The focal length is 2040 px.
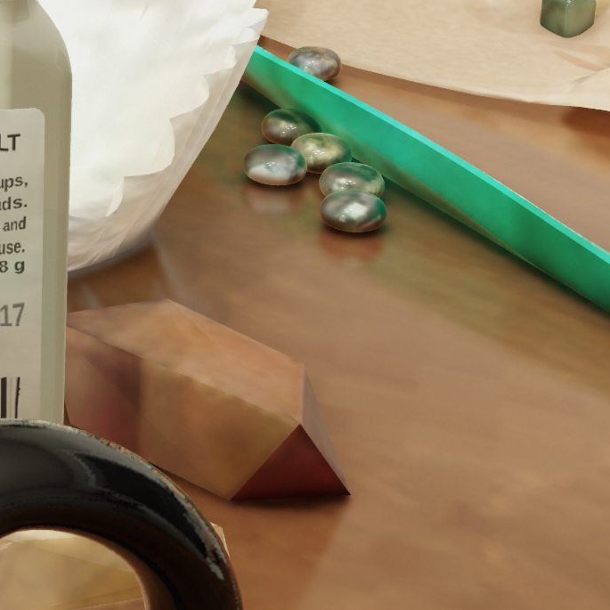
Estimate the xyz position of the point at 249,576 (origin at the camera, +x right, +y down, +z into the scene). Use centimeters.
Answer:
(-1.0, 4.7, 35.1)

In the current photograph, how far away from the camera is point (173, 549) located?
0.216 metres

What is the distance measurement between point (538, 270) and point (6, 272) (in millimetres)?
180

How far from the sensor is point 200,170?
53.8 centimetres

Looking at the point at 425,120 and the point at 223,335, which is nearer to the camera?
the point at 223,335

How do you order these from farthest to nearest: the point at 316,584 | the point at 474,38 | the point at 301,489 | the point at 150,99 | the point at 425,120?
the point at 474,38 → the point at 425,120 → the point at 150,99 → the point at 301,489 → the point at 316,584

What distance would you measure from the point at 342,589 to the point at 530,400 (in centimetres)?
9.0

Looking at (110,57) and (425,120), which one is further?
(425,120)

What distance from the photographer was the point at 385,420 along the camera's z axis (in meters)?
0.410

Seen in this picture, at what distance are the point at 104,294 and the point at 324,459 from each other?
0.107 meters

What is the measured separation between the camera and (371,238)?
50.2 cm

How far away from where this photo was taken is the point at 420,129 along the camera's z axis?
1.914 feet

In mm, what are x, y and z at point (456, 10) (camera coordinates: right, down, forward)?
(50, -98, 679)

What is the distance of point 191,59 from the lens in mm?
520

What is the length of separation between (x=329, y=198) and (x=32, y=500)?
306mm

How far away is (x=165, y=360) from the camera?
37.6cm

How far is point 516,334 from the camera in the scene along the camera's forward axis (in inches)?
17.92
